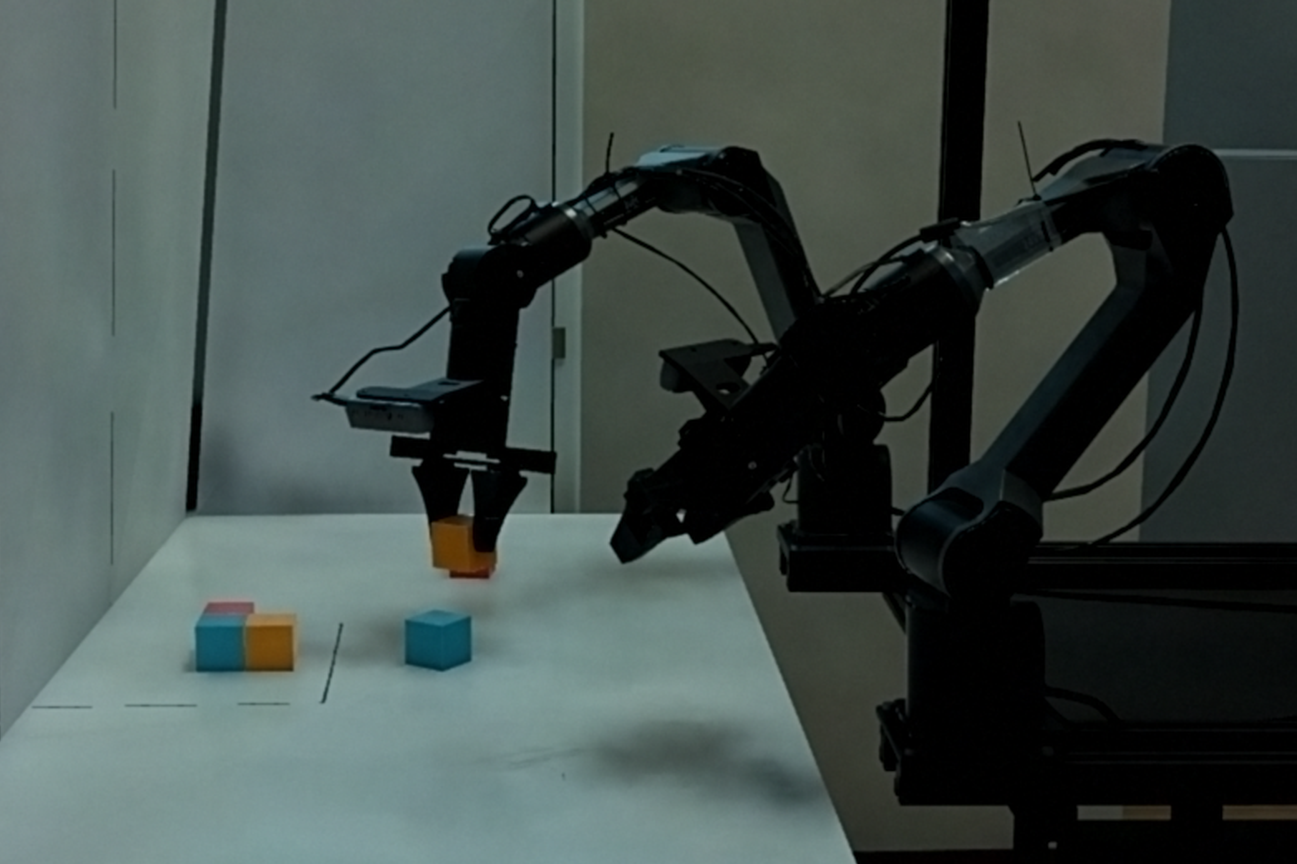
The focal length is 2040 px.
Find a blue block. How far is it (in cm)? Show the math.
Pixel: (435, 645)
Endpoints: (405, 640), (471, 640)
Apparent size = 471 − 405 = 66 px
Physical size ≈ 5.5 cm
Depth = focal length × physical size / apparent size = 2040 × 5.5 / 66 = 170.0 cm
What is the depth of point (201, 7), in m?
2.129
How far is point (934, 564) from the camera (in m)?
1.394
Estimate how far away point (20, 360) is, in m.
1.532
